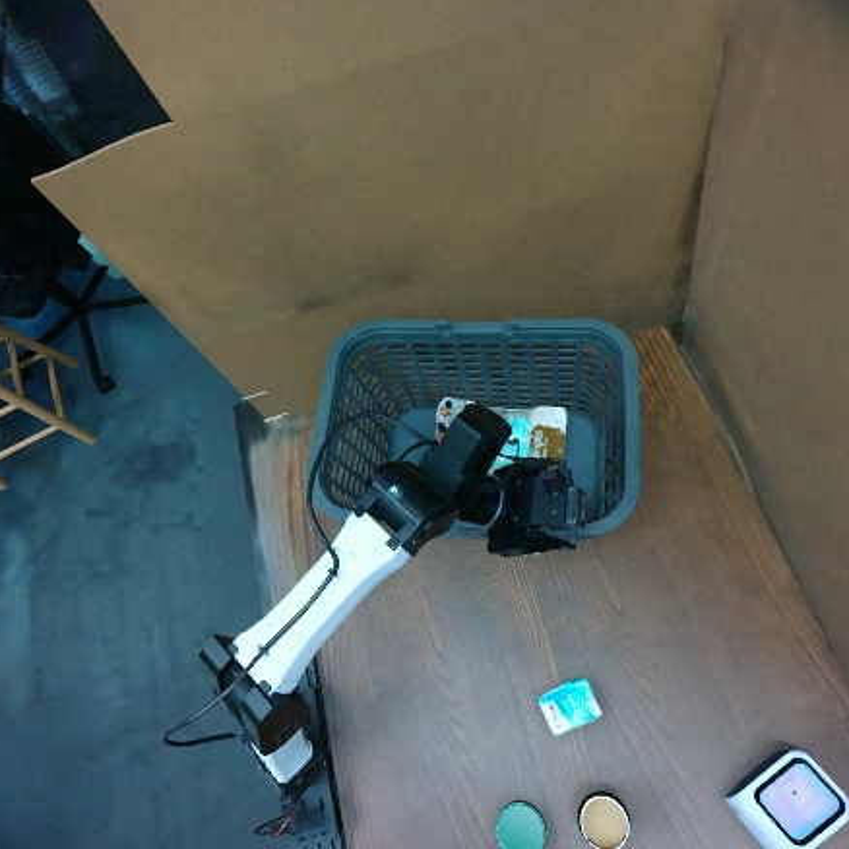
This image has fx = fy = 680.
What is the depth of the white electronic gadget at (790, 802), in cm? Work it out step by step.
Real span ≈ 12.1 cm
Edges: (753, 835), (825, 773)
Span in the image = √((825 - 753)² + (835 - 773)²) = 95 px
Depth = focal length · real span / span in the image = 680 · 12.1 / 95 = 86.6 cm
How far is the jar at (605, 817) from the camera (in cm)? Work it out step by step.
Real span ≈ 6.6 cm
Edges: (577, 817), (629, 817)
Span in the image = 629 - 577 = 52 px
Depth = focal length · real span / span in the image = 680 · 6.6 / 52 = 86.3 cm
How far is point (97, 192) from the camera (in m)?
0.748
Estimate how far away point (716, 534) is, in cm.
105.7
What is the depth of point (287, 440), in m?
1.276
